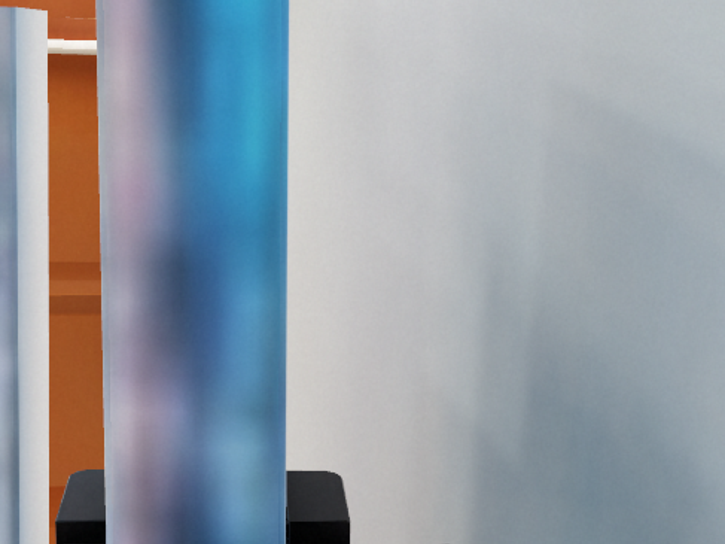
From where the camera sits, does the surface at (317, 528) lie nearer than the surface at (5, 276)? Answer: Yes
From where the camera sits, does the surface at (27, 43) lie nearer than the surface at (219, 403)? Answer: No
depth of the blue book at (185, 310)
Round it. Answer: Around 14 centimetres
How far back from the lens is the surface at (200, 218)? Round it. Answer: Around 14 centimetres
